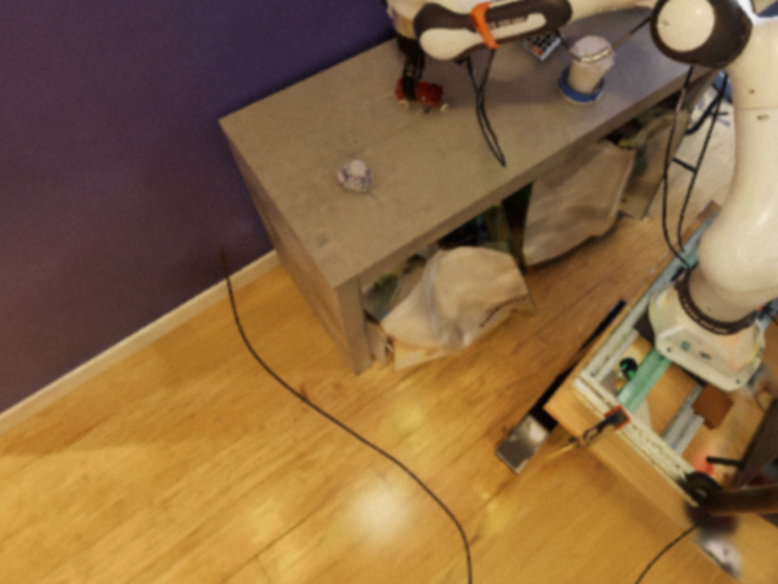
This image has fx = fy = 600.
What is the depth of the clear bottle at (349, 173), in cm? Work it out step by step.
Actual span: about 8.4 cm
Endpoints: (334, 166), (372, 185)
Apparent span = sqrt((372 - 334)^2 + (185 - 166)^2) = 42 px
Distance from the camera = focal length * actual span / apparent span = 600 * 8.4 / 42 = 120.0 cm
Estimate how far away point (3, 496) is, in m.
1.544
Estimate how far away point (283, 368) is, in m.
1.765
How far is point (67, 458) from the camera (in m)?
1.598
